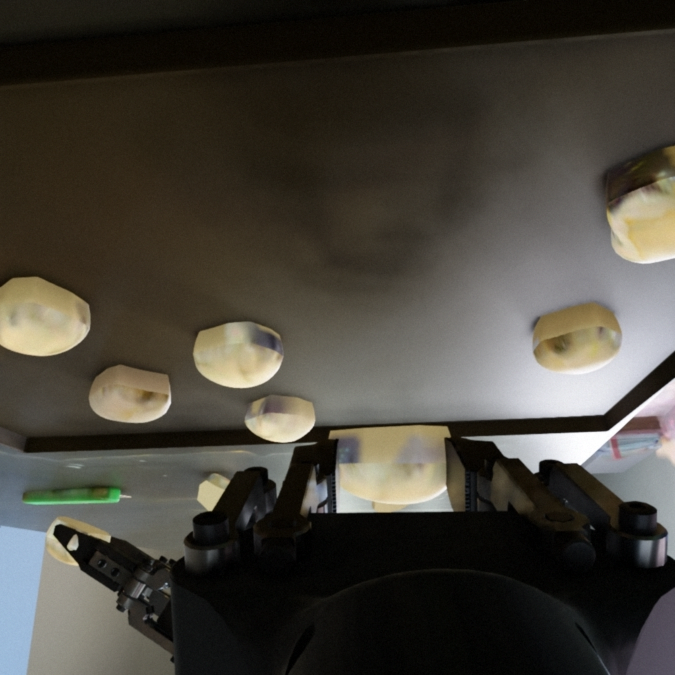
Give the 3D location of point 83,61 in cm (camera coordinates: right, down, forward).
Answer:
(-5.8, -6.3, 15.0)

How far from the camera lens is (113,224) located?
22.8 centimetres

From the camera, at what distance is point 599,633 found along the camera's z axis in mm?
100

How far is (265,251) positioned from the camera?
0.812ft

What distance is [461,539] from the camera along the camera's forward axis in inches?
5.08

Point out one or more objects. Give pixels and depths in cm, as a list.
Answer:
- pale cream chunk (419,471): 20.4 cm
- green handled dough scraper (86,494): 77.0 cm

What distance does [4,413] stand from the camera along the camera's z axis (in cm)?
45.6

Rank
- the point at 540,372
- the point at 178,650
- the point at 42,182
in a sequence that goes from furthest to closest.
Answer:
1. the point at 540,372
2. the point at 42,182
3. the point at 178,650

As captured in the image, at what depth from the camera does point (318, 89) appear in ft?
0.554

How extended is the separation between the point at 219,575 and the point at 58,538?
0.355 metres

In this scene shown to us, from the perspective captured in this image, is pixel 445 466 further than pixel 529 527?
Yes

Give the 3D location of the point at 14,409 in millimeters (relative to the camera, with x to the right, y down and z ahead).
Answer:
(-220, 49, 446)

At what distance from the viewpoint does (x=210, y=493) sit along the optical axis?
69.0 cm

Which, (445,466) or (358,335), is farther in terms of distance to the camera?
(358,335)

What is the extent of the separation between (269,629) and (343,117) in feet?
0.429

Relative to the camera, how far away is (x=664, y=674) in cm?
11.1

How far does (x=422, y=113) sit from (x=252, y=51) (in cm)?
5.3

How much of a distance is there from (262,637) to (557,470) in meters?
0.079
